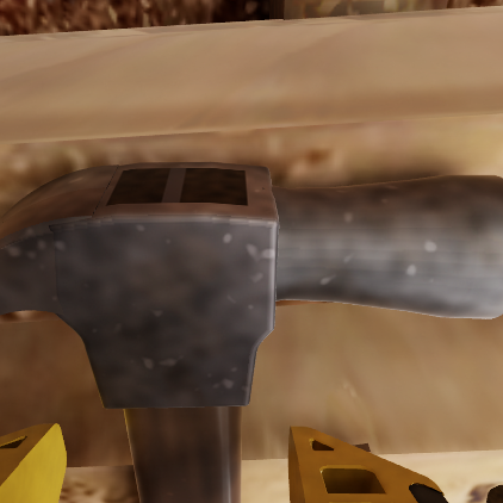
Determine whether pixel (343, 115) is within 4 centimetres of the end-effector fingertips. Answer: No.
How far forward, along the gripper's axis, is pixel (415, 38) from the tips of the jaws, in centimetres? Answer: 8.7 centimetres.
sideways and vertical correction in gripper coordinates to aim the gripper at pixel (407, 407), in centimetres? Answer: Right 7.4 centimetres, down 2.1 centimetres.
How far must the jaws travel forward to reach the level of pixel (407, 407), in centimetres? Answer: 3.8 centimetres.
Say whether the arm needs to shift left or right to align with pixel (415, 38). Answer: Right.
